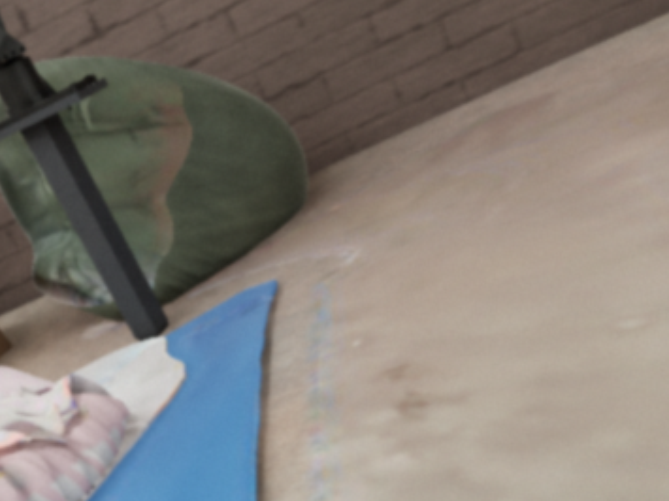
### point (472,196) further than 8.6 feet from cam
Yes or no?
no

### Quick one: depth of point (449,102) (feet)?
6.0

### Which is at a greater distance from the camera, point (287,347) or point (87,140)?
point (87,140)

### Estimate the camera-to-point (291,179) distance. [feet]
5.1

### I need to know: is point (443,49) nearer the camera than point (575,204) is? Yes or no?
no

